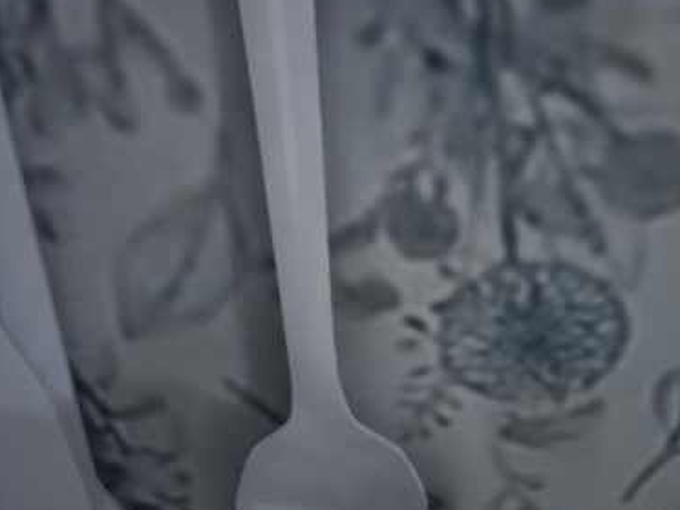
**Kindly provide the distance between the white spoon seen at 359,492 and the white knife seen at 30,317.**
~2.4 inches.

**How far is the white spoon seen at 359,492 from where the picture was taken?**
~5.5 inches.

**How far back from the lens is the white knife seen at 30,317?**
~4.8 inches.

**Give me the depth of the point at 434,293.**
~4.7 inches.

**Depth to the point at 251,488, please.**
~5.3 inches.

